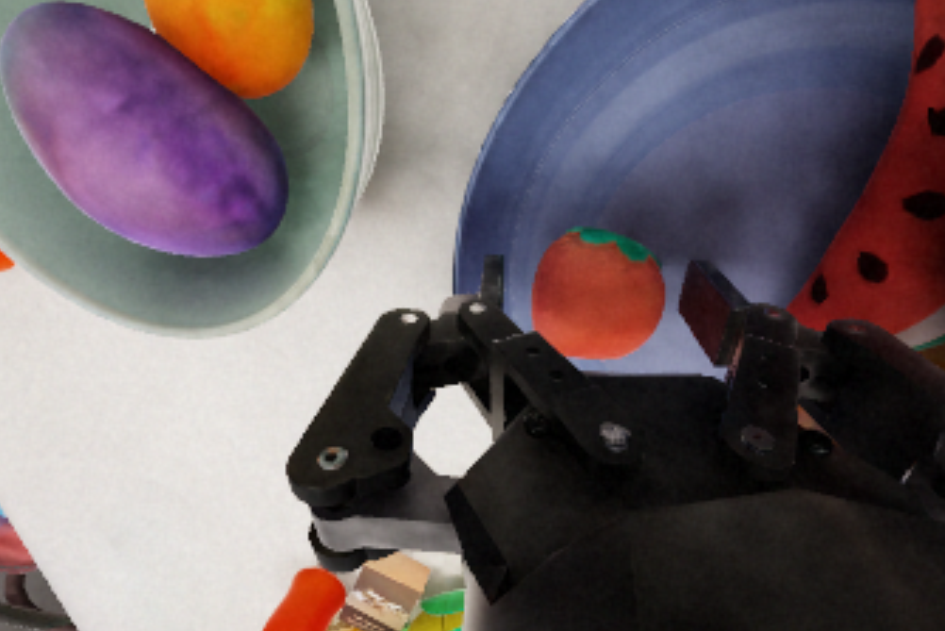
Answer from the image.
measured depth of the orange toy fruit at (233, 29) - 14 cm
the purple toy fruit at (190, 171) breadth - 6 cm
the purple toy fruit at (190, 171) distance to camera - 14 cm
